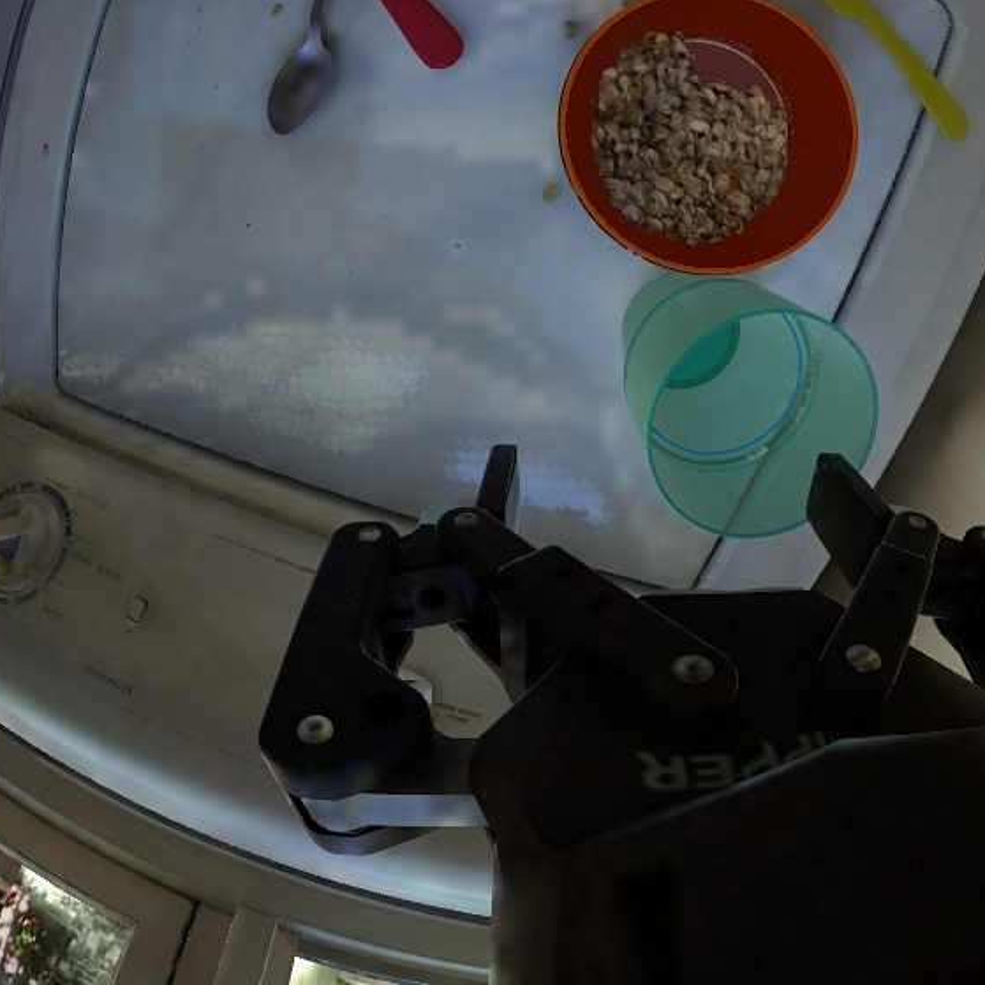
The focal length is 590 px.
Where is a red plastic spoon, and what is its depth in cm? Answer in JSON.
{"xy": [407, 2], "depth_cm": 21.5}
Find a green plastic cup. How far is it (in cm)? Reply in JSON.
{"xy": [749, 393], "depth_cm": 28.5}
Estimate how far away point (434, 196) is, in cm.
27.4
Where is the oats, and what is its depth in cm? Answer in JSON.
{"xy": [689, 226], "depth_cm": 23.7}
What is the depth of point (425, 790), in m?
0.068
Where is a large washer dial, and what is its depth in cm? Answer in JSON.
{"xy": [9, 566], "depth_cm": 25.0}
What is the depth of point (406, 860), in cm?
26.7
